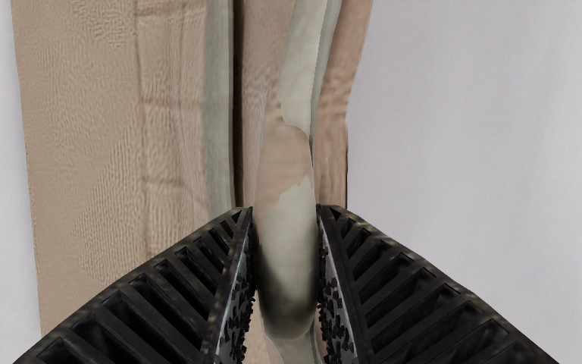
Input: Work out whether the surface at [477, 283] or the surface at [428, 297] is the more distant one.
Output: The surface at [477, 283]
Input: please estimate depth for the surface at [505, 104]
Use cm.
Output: 25.4 centimeters
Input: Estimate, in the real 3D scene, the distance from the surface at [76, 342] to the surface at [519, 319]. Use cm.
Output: 26.2 centimeters
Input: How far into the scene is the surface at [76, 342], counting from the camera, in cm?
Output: 6.5 centimeters
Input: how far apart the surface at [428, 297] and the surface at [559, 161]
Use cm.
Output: 22.1 centimeters
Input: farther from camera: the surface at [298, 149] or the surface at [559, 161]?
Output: The surface at [559, 161]
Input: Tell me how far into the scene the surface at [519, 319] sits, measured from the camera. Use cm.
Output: 27.8 centimeters
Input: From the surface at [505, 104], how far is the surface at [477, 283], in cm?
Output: 9.1 centimeters
